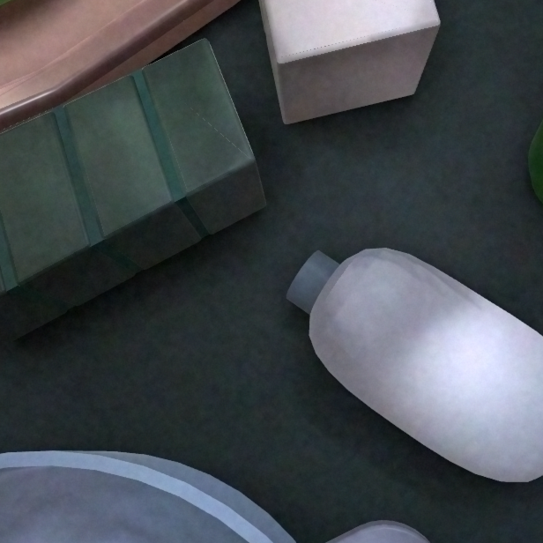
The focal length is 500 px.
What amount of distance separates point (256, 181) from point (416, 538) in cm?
8.9

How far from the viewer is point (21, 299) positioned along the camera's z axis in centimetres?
12.6

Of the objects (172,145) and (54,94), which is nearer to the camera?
(172,145)

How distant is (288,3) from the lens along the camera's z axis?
13.1 centimetres

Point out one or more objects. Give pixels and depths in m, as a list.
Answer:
- white bottle (398, 354): 0.105 m
- dark green box (126, 209): 0.122 m

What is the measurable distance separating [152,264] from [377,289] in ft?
0.236

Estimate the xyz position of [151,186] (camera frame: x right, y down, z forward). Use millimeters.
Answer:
(-29, -20, 123)

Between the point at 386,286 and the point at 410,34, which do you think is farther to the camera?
the point at 410,34

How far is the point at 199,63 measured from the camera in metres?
0.129

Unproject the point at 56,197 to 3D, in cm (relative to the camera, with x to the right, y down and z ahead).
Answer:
(-5.1, -1.8, 12.4)

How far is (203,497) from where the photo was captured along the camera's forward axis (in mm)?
84

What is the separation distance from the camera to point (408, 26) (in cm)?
12.6

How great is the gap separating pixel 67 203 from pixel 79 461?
6.3 centimetres

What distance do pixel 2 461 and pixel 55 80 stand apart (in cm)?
11.0

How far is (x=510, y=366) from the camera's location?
0.344ft

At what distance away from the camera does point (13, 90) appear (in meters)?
0.152

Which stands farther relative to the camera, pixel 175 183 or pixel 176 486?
pixel 175 183

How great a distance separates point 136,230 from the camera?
124 mm
